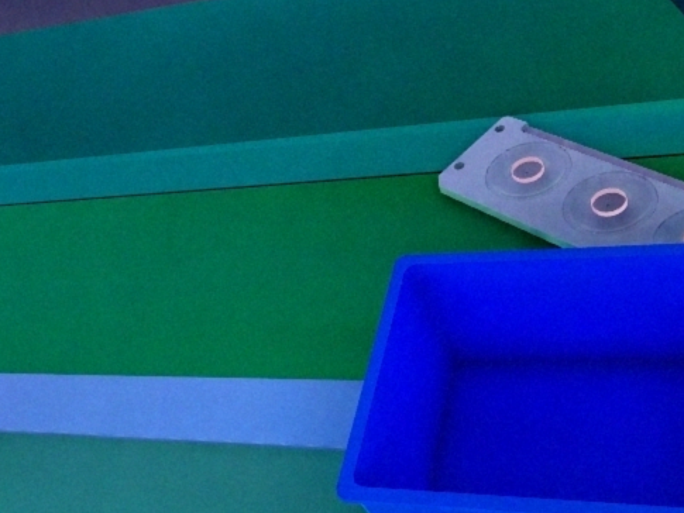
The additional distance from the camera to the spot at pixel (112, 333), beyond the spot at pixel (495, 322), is 15 cm.
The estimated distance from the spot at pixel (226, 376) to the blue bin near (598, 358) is 22 cm.
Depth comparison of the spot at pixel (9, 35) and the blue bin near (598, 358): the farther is the spot at pixel (9, 35).
